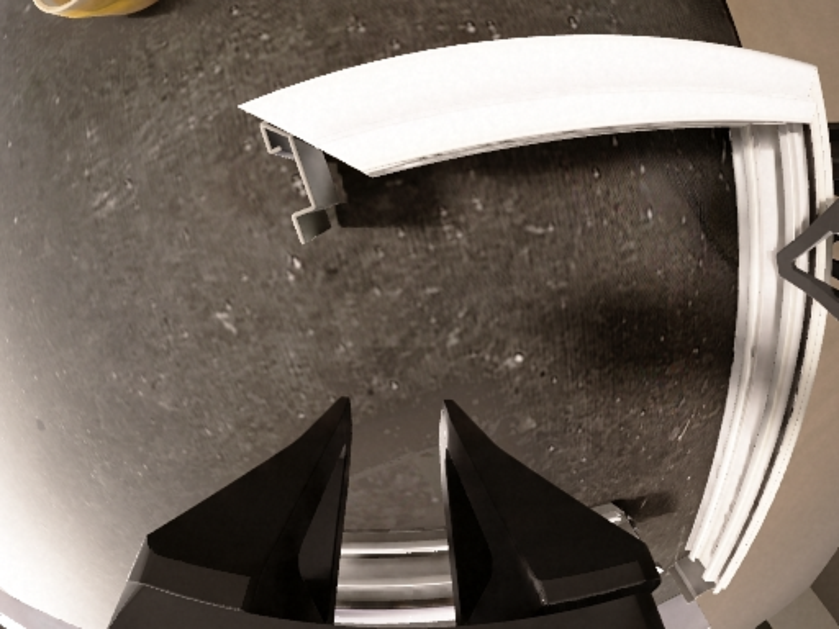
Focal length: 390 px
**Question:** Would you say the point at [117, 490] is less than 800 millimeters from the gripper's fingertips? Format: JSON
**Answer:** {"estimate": true}

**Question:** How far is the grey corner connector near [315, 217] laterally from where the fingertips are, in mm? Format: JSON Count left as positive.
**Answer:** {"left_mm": 35}

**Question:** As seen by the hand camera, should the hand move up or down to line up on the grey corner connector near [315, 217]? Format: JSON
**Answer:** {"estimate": "up"}

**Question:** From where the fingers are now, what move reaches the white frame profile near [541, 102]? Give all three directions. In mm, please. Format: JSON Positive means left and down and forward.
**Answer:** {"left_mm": -49, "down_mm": -90, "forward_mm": 40}

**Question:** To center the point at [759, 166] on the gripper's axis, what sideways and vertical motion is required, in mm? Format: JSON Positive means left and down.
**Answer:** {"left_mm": -237, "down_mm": -87}

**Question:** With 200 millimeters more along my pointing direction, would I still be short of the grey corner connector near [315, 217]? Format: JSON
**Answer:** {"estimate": false}

